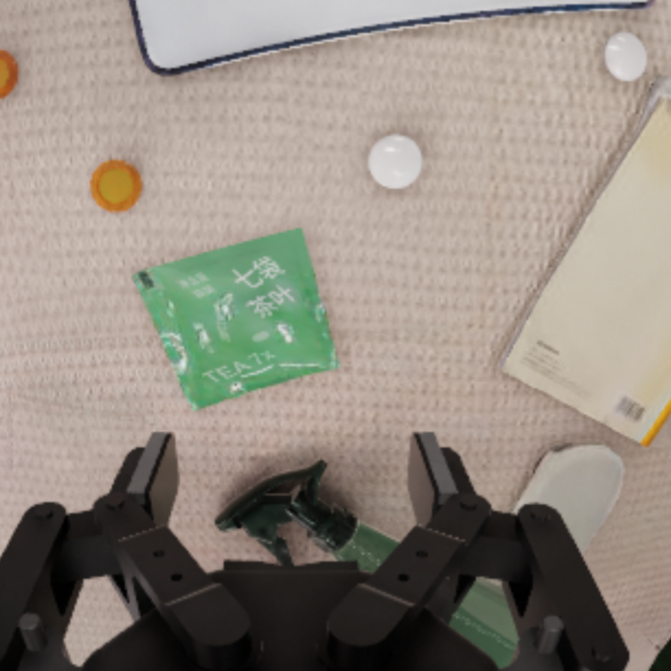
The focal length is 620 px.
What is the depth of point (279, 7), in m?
0.287
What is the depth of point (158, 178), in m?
0.326
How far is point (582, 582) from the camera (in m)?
0.123
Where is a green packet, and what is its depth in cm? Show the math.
Location: (220, 330)
Opposite edges: (162, 342), (319, 295)
Span in the image = sqrt((319 - 162)^2 + (342 - 295)^2) = 164 px
Physical span ≈ 9.7 cm
Depth = focal length * physical span / span in the image = 620 * 9.7 / 164 = 36.7 cm
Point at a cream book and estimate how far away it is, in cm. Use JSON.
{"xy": [595, 330], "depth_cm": 36.0}
